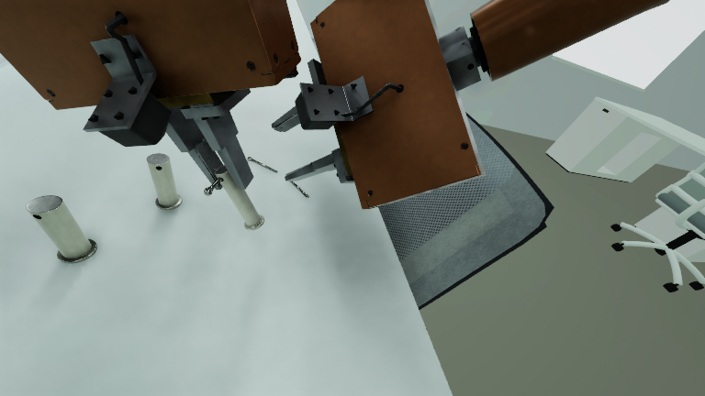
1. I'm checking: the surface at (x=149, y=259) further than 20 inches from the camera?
no
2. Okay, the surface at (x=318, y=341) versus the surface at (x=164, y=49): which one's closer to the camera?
the surface at (x=164, y=49)
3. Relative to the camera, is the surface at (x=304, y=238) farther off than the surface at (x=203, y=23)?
yes
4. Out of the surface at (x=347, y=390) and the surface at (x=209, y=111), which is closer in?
the surface at (x=209, y=111)
